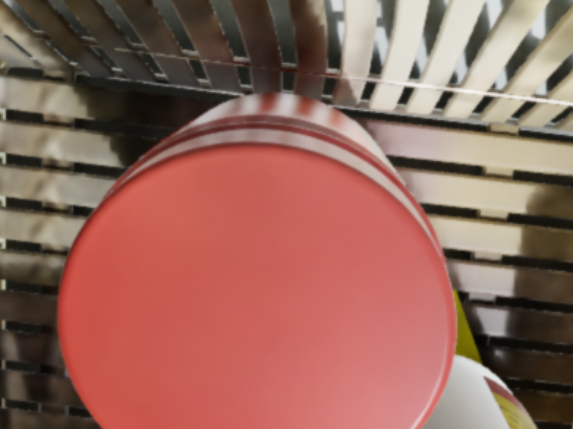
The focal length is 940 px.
Which is closest to the camera between the surface at x=320, y=198 and the surface at x=235, y=0? Tell me briefly.
It's the surface at x=320, y=198.
I want to know how far the surface at x=141, y=138 is from the camera. Tell me briefly.
Looks like 0.273 m.
Tell which is farther away: the surface at x=525, y=126 or the surface at x=22, y=0. Tell me briefly.
The surface at x=525, y=126, I'd say.
From the camera, how far is the surface at x=302, y=218? Tell me briefly.
The camera is 0.146 m from the surface at x=302, y=218.
what depth is the surface at x=251, y=254 at
Tell me briefly.
The depth is 0.147 m.
The surface at x=141, y=138 from the surface at x=302, y=218, distance? Tell me briefly.
roughly 0.136 m
Distance, the surface at x=251, y=254 to the surface at x=235, y=0? Tell me briefly.
About 0.091 m.
